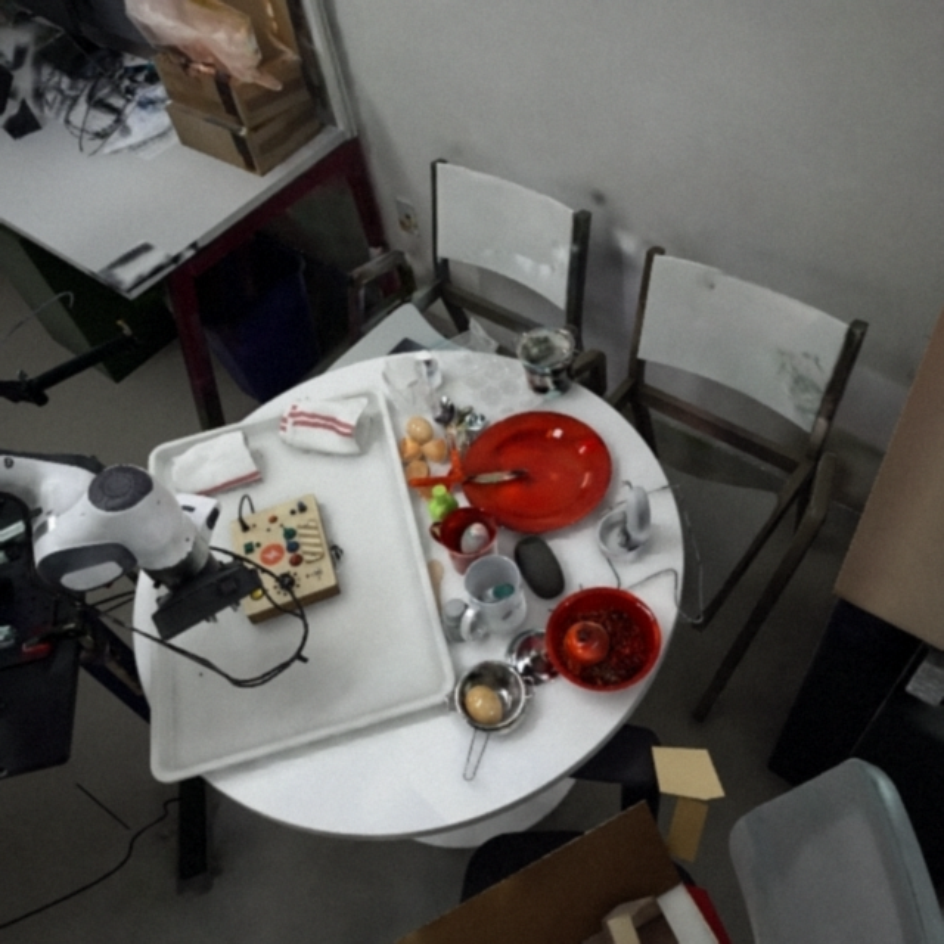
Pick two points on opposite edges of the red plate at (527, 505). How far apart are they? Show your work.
True span ≈ 25.8 cm
Edge pixels: (460, 472), (612, 472)
Apparent span = 612 − 460 = 152 px
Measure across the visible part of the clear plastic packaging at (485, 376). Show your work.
True span ≈ 8.5 cm
Edge pixels: (469, 391), (504, 361)
Apparent span = √((504 − 469)² + (391 − 361)²) = 46 px
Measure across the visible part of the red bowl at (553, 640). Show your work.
True span ≈ 16.0 cm
Edge pixels: (545, 639), (660, 639)
Apparent span = 660 − 545 = 115 px
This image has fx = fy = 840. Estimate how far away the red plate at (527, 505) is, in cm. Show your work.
Depth = focal length × true span / apparent span = 840 × 25.8 / 152 = 142.6 cm
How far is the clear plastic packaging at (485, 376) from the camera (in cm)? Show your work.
Depth = focal length × true span / apparent span = 840 × 8.5 / 46 = 155.2 cm
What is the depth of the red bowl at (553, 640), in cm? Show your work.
Depth = focal length × true span / apparent span = 840 × 16.0 / 115 = 116.9 cm
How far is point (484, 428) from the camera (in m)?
1.532
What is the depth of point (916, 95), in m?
1.312
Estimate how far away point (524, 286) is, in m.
2.307
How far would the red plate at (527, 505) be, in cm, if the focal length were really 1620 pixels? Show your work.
Depth = focal length × true span / apparent span = 1620 × 25.8 / 152 = 275.0 cm
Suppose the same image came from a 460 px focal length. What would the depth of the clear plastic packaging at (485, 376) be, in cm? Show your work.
Depth = focal length × true span / apparent span = 460 × 8.5 / 46 = 85.0 cm
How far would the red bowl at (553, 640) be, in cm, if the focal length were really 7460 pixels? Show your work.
Depth = focal length × true span / apparent span = 7460 × 16.0 / 115 = 1037.9 cm
